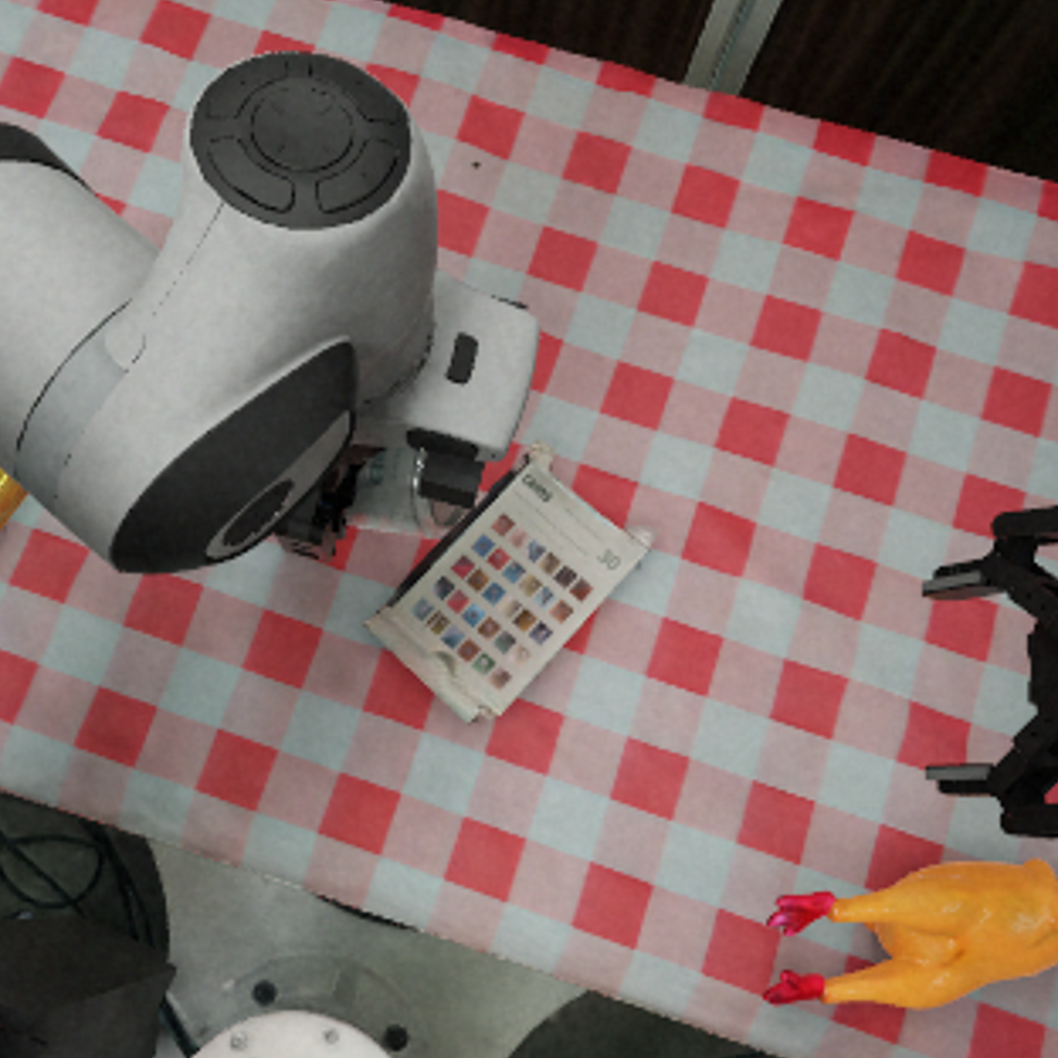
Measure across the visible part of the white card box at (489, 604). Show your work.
Actual span: about 15.8 cm
Edges: (421, 681), (583, 501)
Span in pixels = sqrt((583 - 421)^2 + (681 - 501)^2) = 242 px
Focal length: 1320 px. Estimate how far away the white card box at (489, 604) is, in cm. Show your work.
Distance from the camera = focal length * actual span / span in pixels = 1320 * 15.8 / 242 = 86.2 cm
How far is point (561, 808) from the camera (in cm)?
81.7
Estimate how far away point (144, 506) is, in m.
0.423
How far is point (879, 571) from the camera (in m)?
0.857
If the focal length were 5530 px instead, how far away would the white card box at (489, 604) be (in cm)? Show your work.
Distance from the camera = focal length * actual span / span in pixels = 5530 * 15.8 / 242 = 361.0 cm
